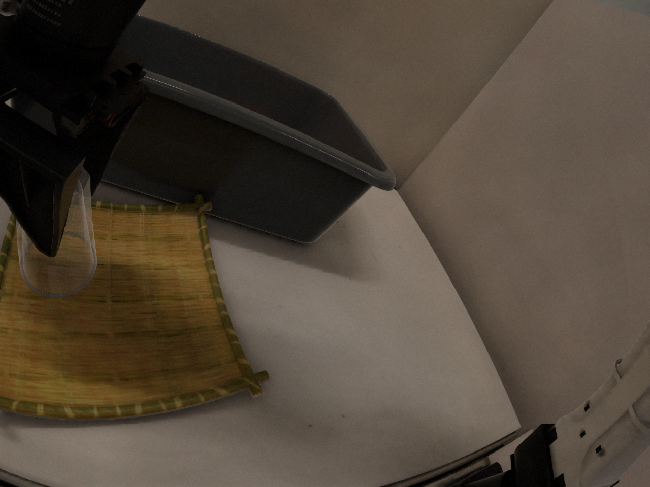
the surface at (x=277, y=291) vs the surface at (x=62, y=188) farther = surface at (x=277, y=291)
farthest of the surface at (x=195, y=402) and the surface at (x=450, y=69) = surface at (x=450, y=69)
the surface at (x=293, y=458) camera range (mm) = 200
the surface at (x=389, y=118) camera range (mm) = 742
